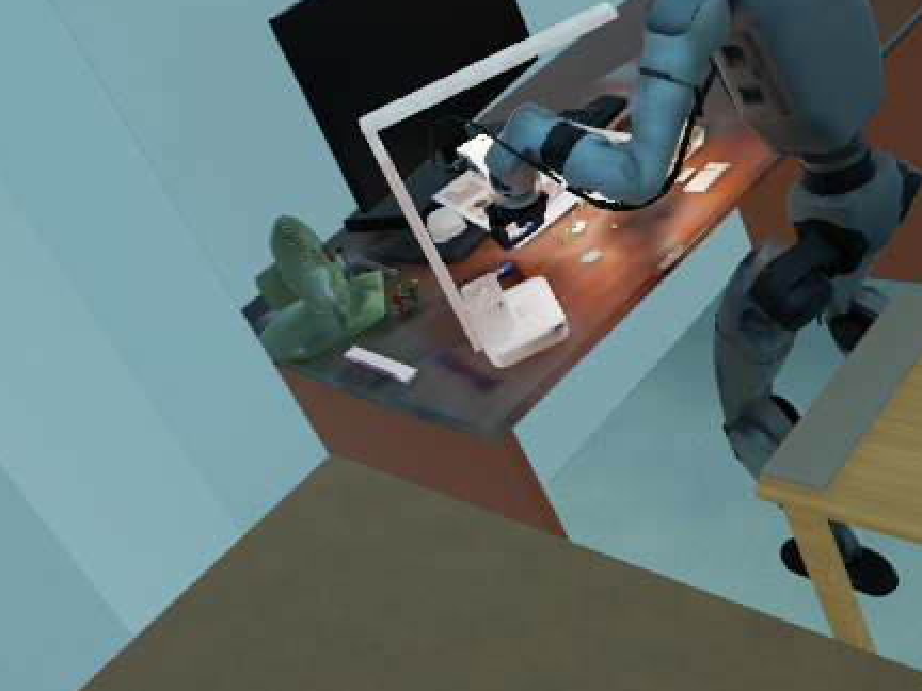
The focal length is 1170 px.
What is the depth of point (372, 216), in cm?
185.7
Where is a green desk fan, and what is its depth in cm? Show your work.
Location: (301, 318)
Endpoints: (258, 289), (384, 281)
Apparent span = sqrt((384 - 258)**2 + (289 - 281)**2) = 126 px
True span ~ 18.8 cm
Depth = focal length * true span / apparent span = 1170 * 18.8 / 126 = 174.6 cm
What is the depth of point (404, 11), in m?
1.771
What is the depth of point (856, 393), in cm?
155.0
